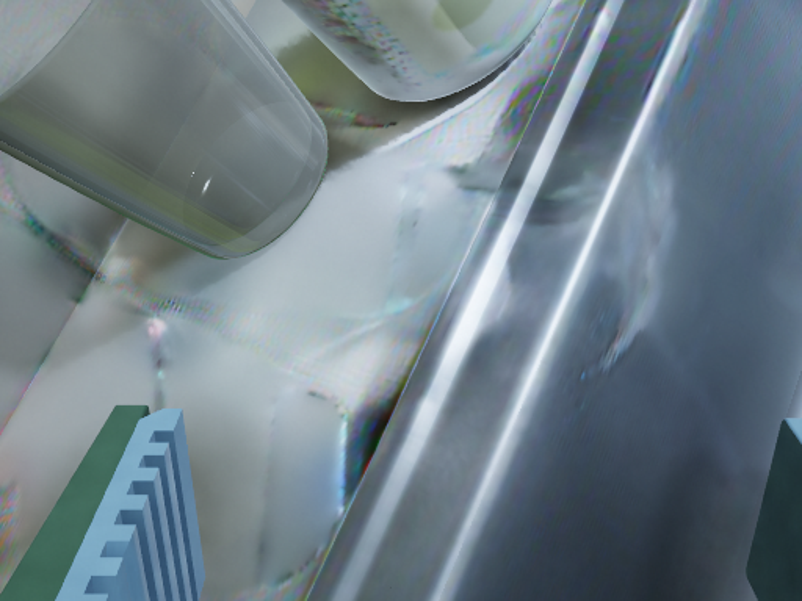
Along where the gripper points, the separation between its tips and point (284, 376) is 13.9 cm.
In the gripper's frame, point (523, 597) sits relative to its pointing line, up or down, at 9.5 cm down.
In the gripper's forward direction, the gap from the tips to point (523, 597) measures 7.7 cm.
Aligning the claw with point (641, 21) in the gripper frame takes 5.8 cm right and 2.4 cm up.
In the left-right direction, point (523, 597) is displaced from the claw by 2.1 cm right.
Ignoring sideways offset, point (641, 21) is ahead of the fingertips along the approach axis by 17.0 cm.
